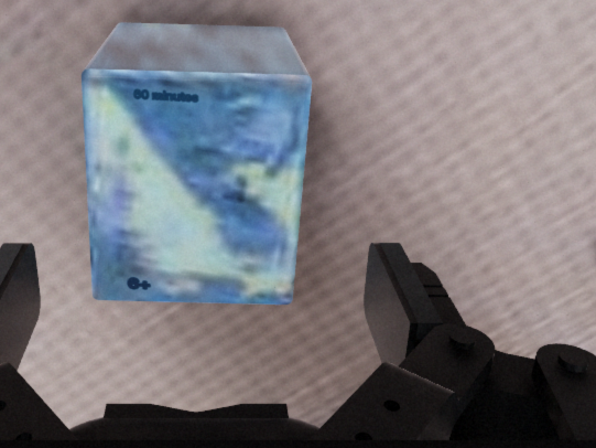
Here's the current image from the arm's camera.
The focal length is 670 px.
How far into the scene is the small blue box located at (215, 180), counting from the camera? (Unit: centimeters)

about 21.1 centimeters

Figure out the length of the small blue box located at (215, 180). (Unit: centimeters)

about 10.5 centimeters

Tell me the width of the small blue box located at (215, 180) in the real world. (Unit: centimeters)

about 6.8 centimeters

